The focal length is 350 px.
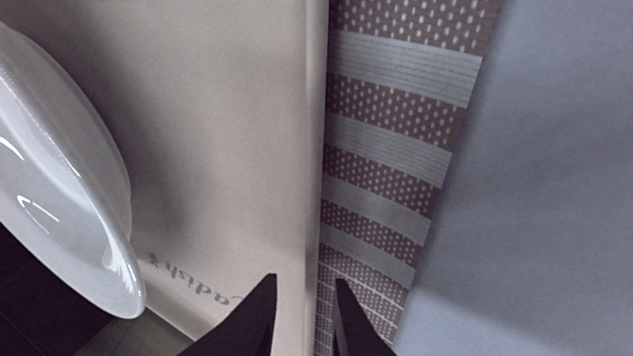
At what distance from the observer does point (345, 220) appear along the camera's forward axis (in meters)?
0.120

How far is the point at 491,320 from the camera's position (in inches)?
4.39

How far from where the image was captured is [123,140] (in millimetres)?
162

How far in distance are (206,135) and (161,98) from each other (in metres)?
0.023

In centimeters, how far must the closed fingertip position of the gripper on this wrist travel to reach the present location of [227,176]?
5.1

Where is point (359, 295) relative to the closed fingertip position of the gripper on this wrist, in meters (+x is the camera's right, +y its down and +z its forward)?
(0.021, 0.010, 0.024)

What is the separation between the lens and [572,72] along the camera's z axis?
0.067m

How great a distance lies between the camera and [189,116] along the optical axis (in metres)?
0.125

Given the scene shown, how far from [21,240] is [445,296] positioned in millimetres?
280

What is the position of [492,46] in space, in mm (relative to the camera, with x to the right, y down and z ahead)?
(36, -27, 71)

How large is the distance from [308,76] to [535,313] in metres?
0.093

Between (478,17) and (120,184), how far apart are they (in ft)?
0.510

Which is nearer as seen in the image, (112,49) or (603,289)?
(603,289)

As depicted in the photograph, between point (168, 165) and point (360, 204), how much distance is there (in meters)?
0.090

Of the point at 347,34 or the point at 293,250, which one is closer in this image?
the point at 347,34

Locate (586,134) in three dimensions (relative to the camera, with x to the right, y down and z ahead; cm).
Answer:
(5.5, -0.9, 7.1)

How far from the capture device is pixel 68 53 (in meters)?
0.146

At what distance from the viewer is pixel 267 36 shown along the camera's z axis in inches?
3.52

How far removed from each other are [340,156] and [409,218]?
2.7 centimetres

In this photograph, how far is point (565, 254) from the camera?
87 mm

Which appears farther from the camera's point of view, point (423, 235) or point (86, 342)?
point (86, 342)

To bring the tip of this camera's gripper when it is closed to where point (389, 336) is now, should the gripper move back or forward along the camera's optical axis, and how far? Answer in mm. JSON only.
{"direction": "forward", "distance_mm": 25}

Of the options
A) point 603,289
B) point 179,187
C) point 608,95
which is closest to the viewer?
point 608,95

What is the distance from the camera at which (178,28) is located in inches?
4.12

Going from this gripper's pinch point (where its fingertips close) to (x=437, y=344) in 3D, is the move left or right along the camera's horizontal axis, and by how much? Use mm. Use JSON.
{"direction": "right", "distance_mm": 50}

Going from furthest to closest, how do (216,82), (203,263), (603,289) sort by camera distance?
(203,263) → (216,82) → (603,289)

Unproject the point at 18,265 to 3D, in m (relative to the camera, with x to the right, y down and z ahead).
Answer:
(-1.140, 0.334, 1.331)
